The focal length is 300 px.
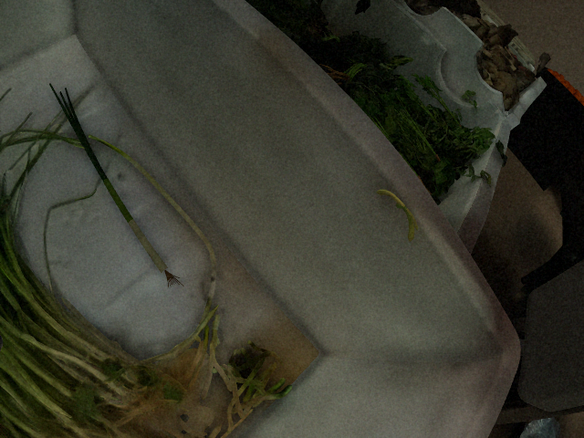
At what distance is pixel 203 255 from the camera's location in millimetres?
278

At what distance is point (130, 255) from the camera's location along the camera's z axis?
9.86 inches

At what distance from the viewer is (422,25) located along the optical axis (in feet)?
1.386

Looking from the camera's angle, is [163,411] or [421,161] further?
[421,161]

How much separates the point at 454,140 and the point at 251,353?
14.02 inches

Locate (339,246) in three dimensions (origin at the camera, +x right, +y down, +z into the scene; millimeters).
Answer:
(27, 16, 168)

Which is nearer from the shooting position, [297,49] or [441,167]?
[297,49]

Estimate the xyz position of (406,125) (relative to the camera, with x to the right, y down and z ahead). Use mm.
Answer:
(143, -116, 345)

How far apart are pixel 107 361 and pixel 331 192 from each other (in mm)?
209

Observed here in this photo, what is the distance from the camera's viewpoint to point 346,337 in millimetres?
232

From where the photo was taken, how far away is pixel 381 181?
12.4 cm

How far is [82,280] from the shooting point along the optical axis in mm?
224

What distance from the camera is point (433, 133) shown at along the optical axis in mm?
357

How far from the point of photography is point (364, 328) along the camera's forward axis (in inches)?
7.97

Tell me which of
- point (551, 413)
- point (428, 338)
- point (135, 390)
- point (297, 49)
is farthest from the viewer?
point (551, 413)

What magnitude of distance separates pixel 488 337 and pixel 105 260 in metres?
0.295

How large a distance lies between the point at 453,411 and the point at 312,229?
12.8 cm
